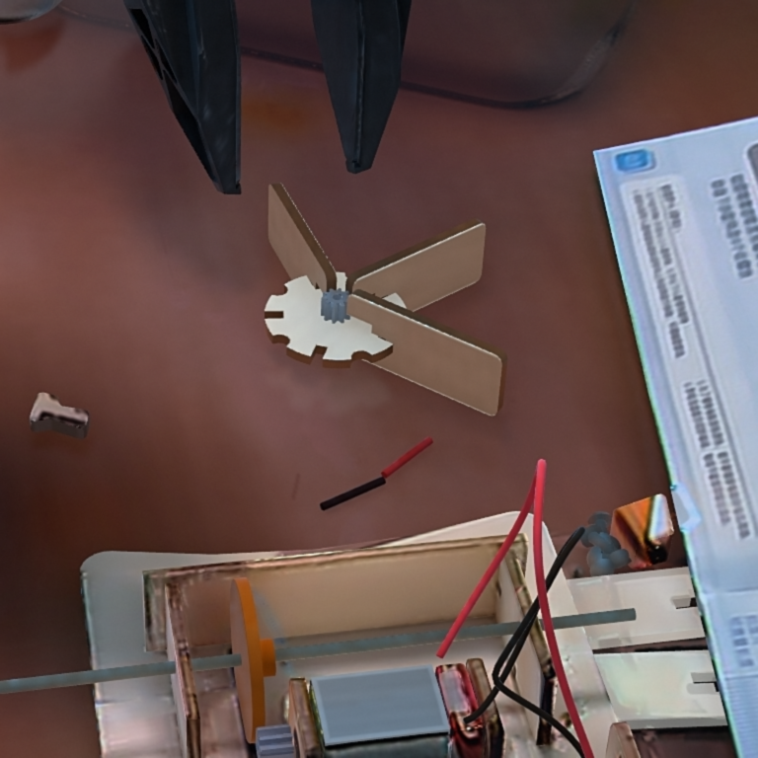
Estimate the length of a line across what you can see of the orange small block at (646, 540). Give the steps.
Physical size ≈ 1.2 cm
Endpoints: (633, 502), (654, 564)
Size in the image = √((654 − 633)² + (564 − 502)²) = 65 px
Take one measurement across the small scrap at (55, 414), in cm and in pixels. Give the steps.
Physical size ≈ 1.1 cm
Endpoints: (31, 411), (89, 420)
Size in the image = √((89 − 31)² + (420 − 411)²) = 59 px
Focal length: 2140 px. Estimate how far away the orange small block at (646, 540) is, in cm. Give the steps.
Depth = focal length × physical size / size in the image = 2140 × 1.2 / 65 = 39.5 cm
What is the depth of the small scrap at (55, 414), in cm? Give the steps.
Depth = focal length × physical size / size in the image = 2140 × 1.1 / 59 = 39.9 cm
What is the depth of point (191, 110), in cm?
40.9
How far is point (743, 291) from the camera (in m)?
0.430
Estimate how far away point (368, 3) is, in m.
0.410
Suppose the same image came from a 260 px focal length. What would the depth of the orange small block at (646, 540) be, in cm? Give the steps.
Depth = focal length × physical size / size in the image = 260 × 1.2 / 65 = 4.8 cm
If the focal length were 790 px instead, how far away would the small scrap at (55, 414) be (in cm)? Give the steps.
Depth = focal length × physical size / size in the image = 790 × 1.1 / 59 = 14.7 cm
